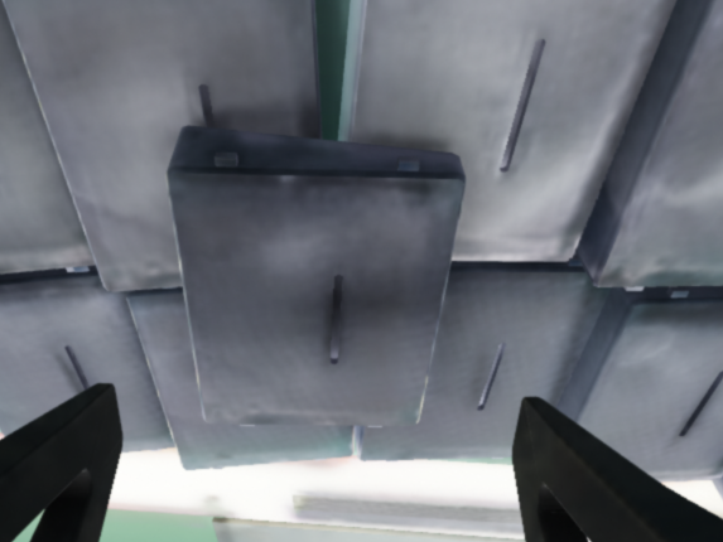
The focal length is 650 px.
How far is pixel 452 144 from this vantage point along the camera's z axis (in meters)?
0.128

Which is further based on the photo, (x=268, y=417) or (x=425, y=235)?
(x=268, y=417)

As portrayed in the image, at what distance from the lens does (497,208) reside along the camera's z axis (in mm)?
141

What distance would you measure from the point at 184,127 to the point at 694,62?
0.306 ft

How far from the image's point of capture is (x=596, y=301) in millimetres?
161

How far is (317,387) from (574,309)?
6.6 cm

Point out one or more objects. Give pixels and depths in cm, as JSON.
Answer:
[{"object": "dark rectangular plastic case", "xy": [278, 303], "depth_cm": 13.9}]

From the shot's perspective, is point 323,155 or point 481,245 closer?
point 323,155

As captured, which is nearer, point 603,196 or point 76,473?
point 76,473

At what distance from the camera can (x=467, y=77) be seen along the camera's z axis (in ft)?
0.391

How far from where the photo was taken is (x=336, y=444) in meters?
0.207

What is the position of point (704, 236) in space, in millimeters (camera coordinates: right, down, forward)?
(72, -7, 140)

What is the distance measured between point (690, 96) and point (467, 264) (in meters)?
0.056

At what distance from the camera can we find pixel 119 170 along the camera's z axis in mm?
135

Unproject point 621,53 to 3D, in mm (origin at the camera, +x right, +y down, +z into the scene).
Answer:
(47, -40, 119)

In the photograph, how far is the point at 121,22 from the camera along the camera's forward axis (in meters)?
0.115

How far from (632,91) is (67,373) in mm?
164

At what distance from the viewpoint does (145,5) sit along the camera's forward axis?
114mm
